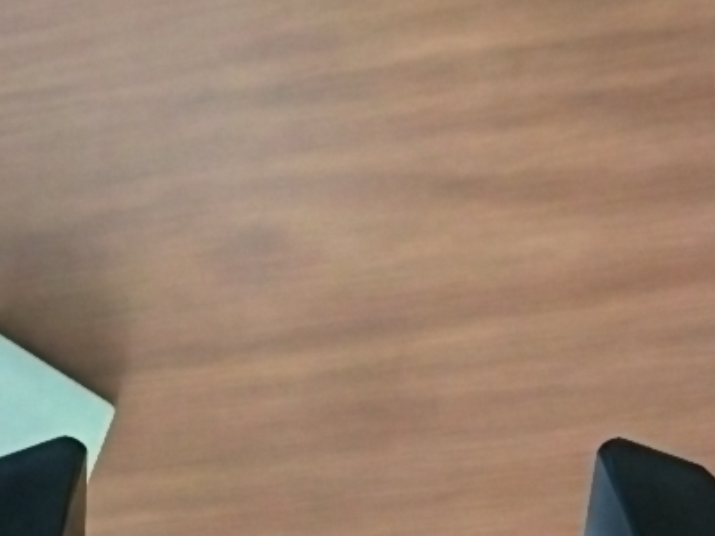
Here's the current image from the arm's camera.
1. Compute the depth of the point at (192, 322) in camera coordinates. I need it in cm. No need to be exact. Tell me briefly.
Along the camera's viewing axis, the point at (192, 322) is 22 cm out.
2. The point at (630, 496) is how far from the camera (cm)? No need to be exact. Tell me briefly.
The range from the camera to the point at (630, 496) is 11 cm.
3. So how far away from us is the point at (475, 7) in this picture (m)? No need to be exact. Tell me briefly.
The point at (475, 7) appears at a camera distance of 0.18 m.
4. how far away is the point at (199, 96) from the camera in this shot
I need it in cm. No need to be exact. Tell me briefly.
The point at (199, 96) appears at a camera distance of 19 cm.
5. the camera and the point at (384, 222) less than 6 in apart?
no
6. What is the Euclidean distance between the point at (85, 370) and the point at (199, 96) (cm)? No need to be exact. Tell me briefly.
The 3D distance between the point at (85, 370) and the point at (199, 96) comes to 7 cm.
